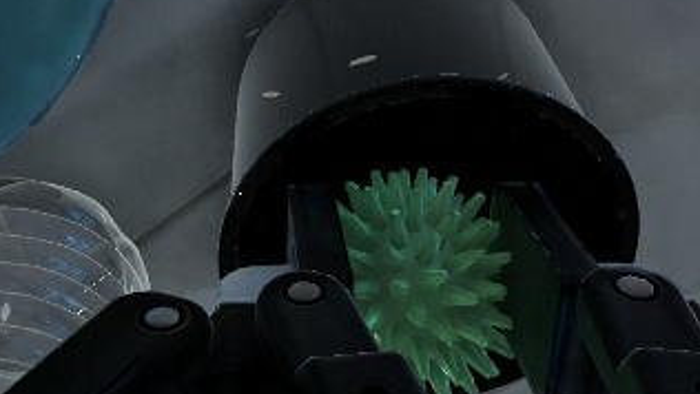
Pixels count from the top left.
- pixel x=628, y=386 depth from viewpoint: 4.3 in
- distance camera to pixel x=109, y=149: 9.3 in
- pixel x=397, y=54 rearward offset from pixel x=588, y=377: 1.6 in
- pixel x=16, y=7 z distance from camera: 7.3 in
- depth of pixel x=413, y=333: 6.4 in
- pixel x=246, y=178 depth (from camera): 6.7 in
